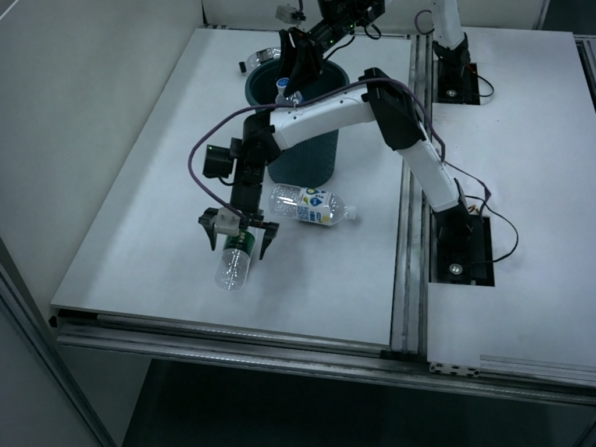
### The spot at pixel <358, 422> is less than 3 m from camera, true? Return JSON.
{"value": true}

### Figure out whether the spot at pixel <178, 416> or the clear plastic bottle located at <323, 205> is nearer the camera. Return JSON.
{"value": "clear plastic bottle located at <323, 205>"}

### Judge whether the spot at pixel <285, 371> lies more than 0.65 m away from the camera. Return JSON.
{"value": true}

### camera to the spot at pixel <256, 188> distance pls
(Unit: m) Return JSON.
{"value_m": 1.13}

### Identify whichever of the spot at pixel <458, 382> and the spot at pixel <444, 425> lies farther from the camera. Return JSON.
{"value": "spot at pixel <444, 425>"}

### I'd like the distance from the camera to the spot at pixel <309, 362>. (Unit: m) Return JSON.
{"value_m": 1.21}

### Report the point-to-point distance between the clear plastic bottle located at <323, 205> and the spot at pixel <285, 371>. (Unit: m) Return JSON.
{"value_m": 0.37}

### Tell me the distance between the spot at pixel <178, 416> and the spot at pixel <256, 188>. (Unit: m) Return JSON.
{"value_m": 1.05}

